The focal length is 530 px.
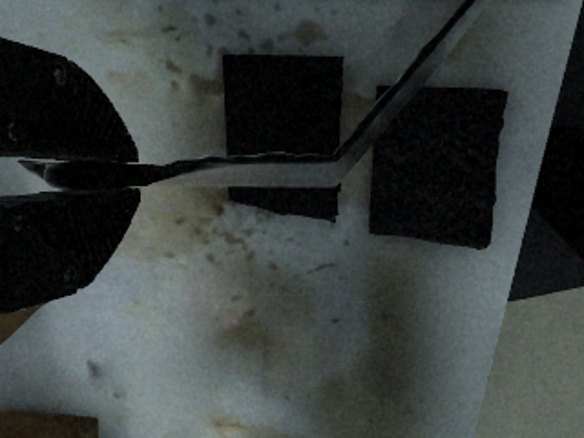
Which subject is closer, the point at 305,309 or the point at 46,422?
the point at 305,309

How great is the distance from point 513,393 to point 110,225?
4.630ft

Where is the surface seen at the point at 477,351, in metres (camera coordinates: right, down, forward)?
(0.189, 0.134, 0.520)

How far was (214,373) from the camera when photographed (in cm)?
57.1

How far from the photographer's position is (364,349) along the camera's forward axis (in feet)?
1.771

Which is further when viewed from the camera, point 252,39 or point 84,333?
point 84,333

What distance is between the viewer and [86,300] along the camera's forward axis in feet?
1.837

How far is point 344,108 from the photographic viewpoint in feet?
1.508

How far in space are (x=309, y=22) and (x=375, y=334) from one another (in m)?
0.304

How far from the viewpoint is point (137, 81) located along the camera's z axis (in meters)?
0.477

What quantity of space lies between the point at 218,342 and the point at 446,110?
1.069 feet

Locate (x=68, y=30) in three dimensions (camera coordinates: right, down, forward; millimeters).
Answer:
(-191, -163, 471)

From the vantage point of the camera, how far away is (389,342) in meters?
0.533

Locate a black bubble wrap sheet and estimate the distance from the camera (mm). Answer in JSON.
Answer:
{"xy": [455, 201], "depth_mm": 443}

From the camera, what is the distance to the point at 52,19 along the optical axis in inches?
18.52

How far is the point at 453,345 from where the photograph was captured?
20.56 inches

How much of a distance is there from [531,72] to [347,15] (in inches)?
6.28
